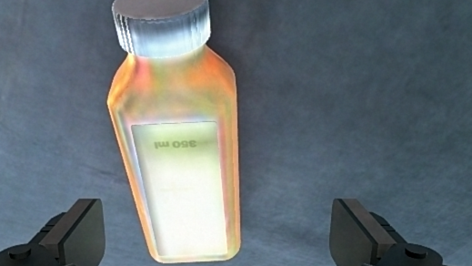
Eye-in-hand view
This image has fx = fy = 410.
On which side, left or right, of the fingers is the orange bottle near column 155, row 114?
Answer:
left
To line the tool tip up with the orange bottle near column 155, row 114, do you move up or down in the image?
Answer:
up
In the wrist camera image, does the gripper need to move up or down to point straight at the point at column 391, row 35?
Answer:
up
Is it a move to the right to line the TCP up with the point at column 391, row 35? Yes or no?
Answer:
yes
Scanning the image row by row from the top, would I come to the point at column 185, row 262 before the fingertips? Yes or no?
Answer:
no
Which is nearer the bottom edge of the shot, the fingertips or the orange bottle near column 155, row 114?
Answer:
the fingertips
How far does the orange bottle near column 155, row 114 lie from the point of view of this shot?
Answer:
approximately 188mm
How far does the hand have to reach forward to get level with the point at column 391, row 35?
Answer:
approximately 79mm
